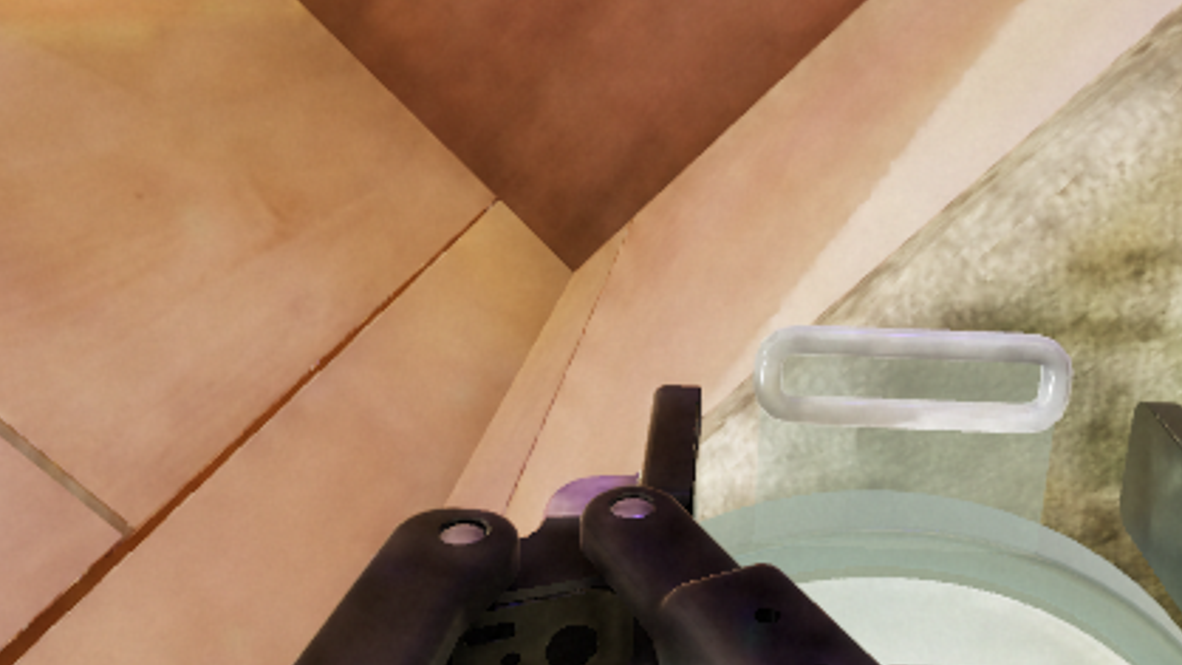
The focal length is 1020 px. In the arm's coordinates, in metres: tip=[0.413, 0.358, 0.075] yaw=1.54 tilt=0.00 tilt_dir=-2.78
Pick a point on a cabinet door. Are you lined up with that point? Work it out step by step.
Cabinet door: at (120, 273)
Spot straight below the gripper: (897, 405)
Offset right in the image ≈ -0.309 m
Offset up in the image ≈ -0.069 m, after correcting for the viewing angle (in raw pixels, the point is above the landing spot)
Image right, in the arm's axes = (cos(yaw), sin(yaw)) = (cos(1.54), sin(1.54)) = (0.031, 1.000)
Image up, in the arm's axes = (-sin(yaw), cos(yaw)) = (-1.000, 0.031)
Move = offset right · image right + offset up · image up = -0.309 · (0.031, 1.000) + (-0.069) · (-1.000, 0.031) = (0.059, -0.311) m
Goal = tip + move = (0.413, 0.358) + (0.059, -0.311) = (0.472, 0.047) m
Distance to move = √(0.059² + (-0.311)²) = 0.317 m
Lined up (within 0.02 m)? 0.317 ≥ 0.02, so no
